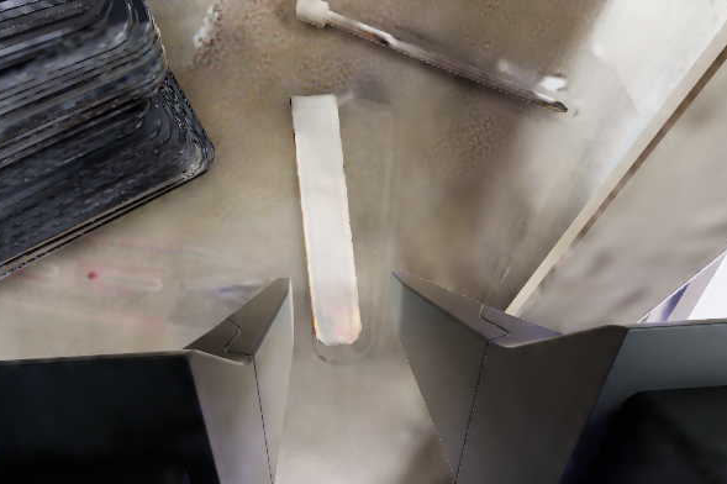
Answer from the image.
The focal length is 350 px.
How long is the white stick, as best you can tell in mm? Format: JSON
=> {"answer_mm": 95}
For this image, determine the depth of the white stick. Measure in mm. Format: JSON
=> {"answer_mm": 135}
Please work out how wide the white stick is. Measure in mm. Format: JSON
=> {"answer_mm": 18}
